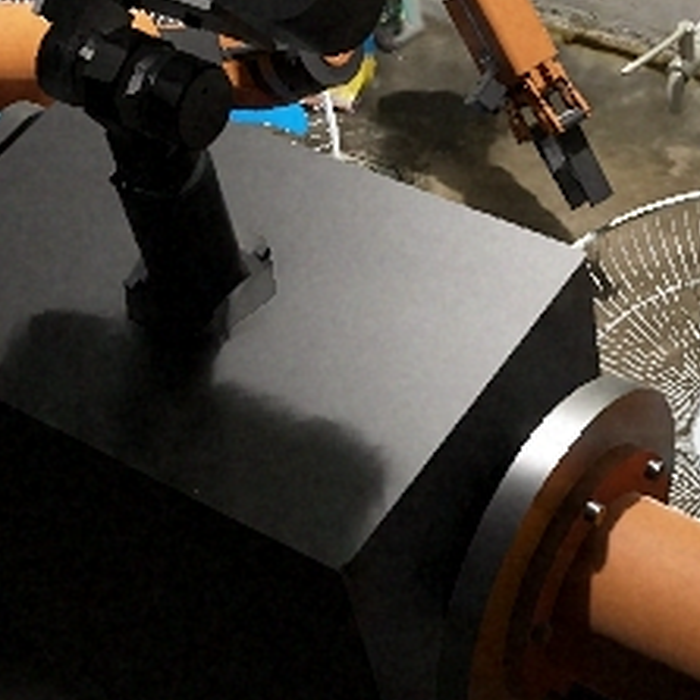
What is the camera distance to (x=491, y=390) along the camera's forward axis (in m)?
0.723

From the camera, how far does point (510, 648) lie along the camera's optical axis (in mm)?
722

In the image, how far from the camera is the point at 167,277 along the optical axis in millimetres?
750

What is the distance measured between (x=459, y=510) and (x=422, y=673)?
77 mm

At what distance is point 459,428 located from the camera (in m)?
0.712

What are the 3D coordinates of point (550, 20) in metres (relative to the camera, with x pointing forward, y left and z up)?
(1.807, -0.197, 0.324)

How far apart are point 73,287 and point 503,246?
185mm

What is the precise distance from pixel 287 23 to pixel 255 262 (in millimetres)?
147

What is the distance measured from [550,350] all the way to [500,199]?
93.0 cm

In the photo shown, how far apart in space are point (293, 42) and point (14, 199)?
0.210 metres

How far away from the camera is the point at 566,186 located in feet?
5.015

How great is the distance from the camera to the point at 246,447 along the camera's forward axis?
28.26 inches

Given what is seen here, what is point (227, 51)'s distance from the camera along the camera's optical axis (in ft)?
3.968

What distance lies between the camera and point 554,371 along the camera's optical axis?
2.519ft

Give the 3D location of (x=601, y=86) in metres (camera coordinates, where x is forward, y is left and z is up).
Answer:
(1.749, -0.239, 0.251)

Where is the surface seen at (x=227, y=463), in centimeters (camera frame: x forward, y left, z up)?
(71.4, 4.8, -4.4)

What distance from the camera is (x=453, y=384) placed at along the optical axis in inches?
28.36
